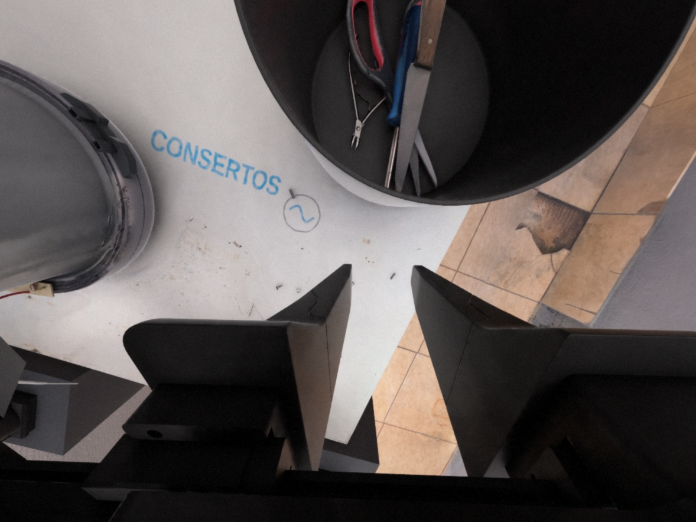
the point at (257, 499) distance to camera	1.1 in
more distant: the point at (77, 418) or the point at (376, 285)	the point at (77, 418)
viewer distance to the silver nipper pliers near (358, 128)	9.2 in
